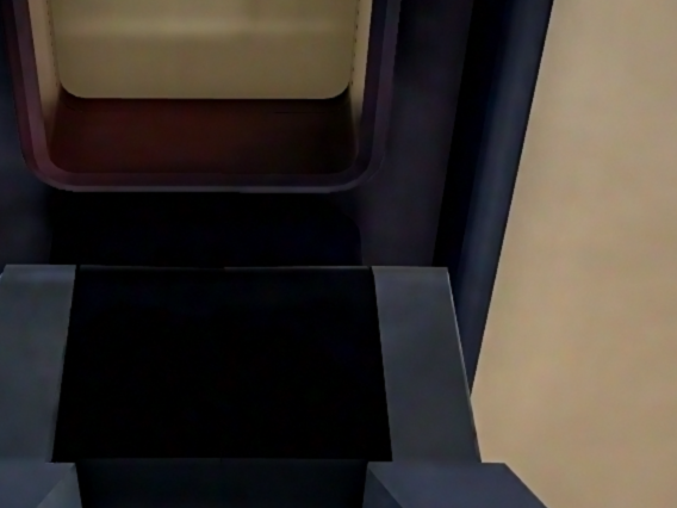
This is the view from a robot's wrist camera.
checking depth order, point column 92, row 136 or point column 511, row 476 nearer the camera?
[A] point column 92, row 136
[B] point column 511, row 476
B
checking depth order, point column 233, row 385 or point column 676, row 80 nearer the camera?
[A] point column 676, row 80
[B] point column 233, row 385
B
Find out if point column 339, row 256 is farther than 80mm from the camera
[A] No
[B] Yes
B
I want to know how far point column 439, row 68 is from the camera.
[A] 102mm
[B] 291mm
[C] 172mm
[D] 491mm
A
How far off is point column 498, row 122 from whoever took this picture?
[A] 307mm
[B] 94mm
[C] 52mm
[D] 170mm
B
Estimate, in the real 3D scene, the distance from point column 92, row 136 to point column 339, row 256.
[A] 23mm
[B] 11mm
A
